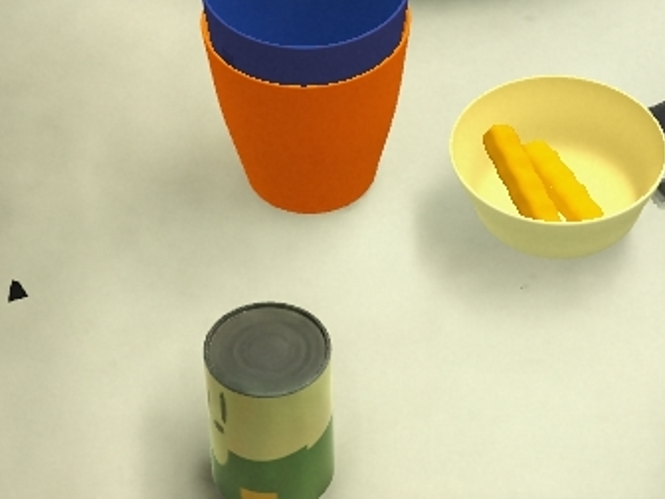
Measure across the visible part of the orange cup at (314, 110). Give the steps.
True size ≈ 6.5 cm
Endpoints: (221, 112), (395, 109)
Apparent size = √((395 - 221)² + (112 - 109)²) = 174 px
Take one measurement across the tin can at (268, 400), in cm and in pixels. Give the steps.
True size ≈ 4.2 cm
Endpoints: (208, 402), (332, 398)
Apparent size = √((332 - 208)² + (402 - 398)²) = 124 px
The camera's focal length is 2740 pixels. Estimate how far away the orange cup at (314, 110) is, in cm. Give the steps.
Distance = focal length · true size / apparent size = 2740 · 6.5 / 174 = 102.4 cm
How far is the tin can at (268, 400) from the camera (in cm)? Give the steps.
Distance = focal length · true size / apparent size = 2740 · 4.2 / 124 = 92.8 cm
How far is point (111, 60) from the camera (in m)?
1.124
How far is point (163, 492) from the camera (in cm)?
95.5
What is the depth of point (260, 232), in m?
1.050
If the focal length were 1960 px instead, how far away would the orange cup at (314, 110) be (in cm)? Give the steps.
Distance = focal length · true size / apparent size = 1960 · 6.5 / 174 = 73.2 cm
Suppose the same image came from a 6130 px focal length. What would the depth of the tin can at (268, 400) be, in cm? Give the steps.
Distance = focal length · true size / apparent size = 6130 · 4.2 / 124 = 207.6 cm
